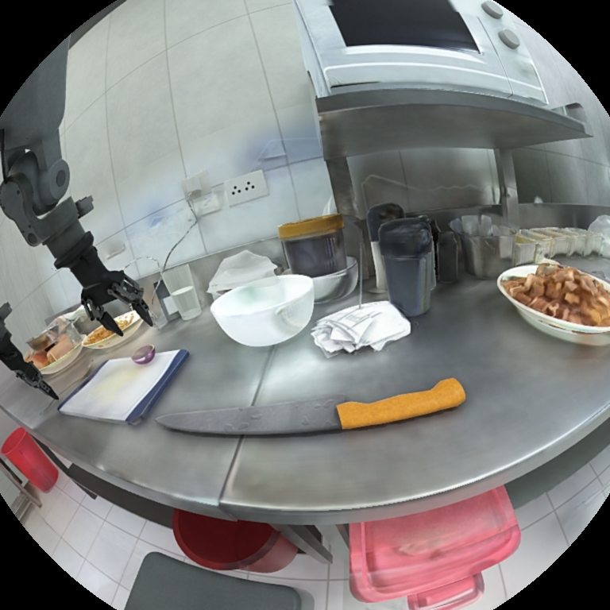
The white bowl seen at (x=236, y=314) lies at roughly 13 in from the camera.
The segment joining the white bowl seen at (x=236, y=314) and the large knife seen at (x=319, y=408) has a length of 7 in.
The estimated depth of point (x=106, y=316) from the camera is 13 in.
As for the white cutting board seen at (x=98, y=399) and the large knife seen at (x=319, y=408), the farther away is the white cutting board.
